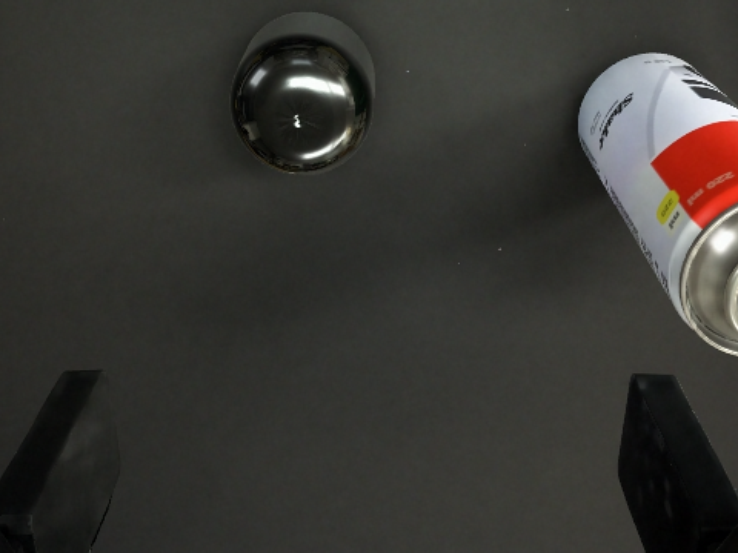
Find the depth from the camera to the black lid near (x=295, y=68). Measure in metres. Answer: 0.315 metres.
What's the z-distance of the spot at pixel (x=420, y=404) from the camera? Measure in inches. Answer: It's roughly 17.3 inches from the lens.
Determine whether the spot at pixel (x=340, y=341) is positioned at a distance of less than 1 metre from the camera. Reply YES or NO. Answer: YES
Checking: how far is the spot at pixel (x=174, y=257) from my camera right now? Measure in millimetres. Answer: Around 403 millimetres.
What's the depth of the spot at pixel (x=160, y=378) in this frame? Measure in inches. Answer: Approximately 17.0 inches.
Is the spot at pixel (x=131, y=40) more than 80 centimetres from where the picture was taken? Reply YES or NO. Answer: NO
